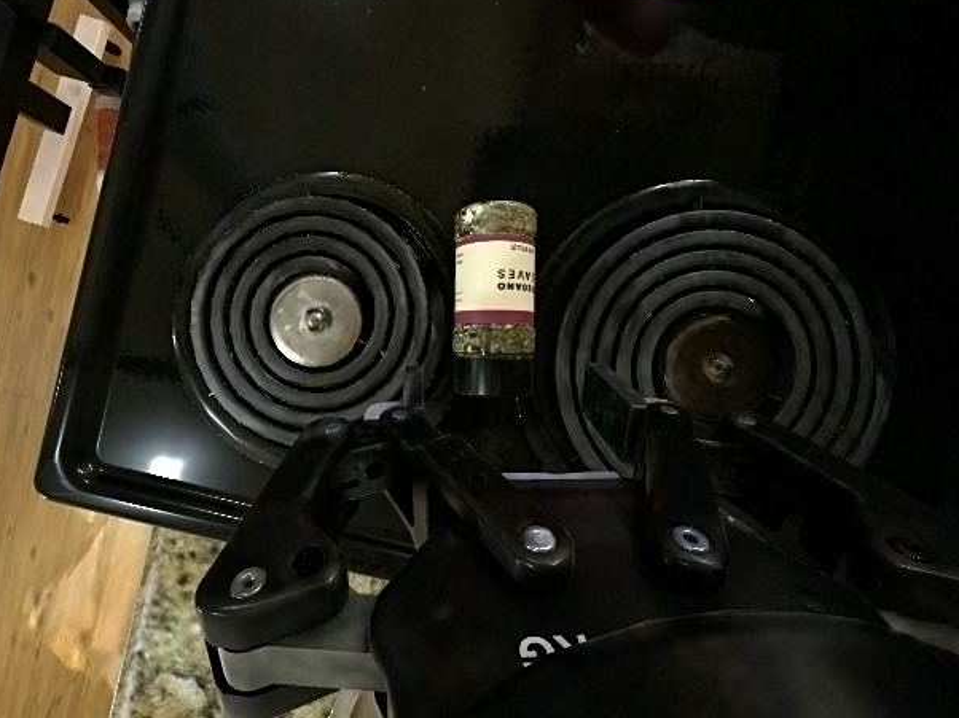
Give me the width of the burner at pixel (x=322, y=308), please. Report lengths in mm.
144mm
Please tell me how long the spice jar at pixel (x=508, y=287) is. Report lengths in mm.
81mm
Am I right that the spice jar at pixel (x=508, y=287) is wider than 20mm? (yes/no)
yes
